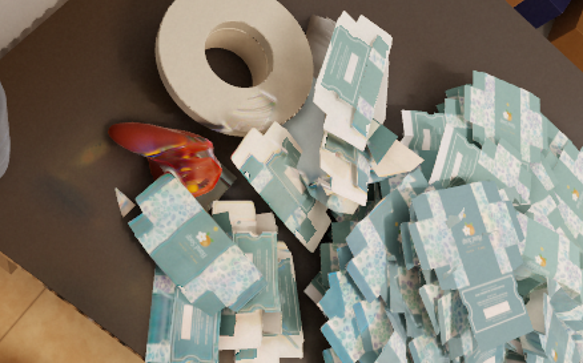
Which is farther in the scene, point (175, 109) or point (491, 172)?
point (491, 172)

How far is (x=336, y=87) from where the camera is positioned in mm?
537

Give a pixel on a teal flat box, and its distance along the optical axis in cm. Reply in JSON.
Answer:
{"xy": [481, 255], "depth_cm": 59.2}

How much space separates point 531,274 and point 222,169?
36.7 cm

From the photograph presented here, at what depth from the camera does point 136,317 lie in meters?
0.526

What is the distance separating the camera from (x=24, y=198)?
508mm

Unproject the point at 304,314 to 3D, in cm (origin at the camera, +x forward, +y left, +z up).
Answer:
(60.2, -1.3, -14.2)

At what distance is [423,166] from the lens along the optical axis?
66.1cm

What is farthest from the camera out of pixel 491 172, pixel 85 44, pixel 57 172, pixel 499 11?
pixel 499 11

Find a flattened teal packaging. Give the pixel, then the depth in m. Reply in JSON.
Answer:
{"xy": [181, 335], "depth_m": 0.525}

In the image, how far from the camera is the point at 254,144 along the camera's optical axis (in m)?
0.548

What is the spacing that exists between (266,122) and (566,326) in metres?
0.449

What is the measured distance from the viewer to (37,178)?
1.699 ft

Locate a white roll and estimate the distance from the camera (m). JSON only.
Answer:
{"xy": [238, 40], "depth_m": 0.621}

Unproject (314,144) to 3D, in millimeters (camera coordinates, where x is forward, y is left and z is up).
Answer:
(599, -24, 40)

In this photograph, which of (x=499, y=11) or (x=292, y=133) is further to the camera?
(x=499, y=11)

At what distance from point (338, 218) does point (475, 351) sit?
19.6cm

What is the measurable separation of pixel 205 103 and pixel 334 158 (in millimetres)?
138

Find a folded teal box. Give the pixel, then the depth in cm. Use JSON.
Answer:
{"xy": [176, 247], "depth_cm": 53.2}

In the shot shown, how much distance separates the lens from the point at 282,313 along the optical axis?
0.578 metres

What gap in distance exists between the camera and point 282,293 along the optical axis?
58.4 cm
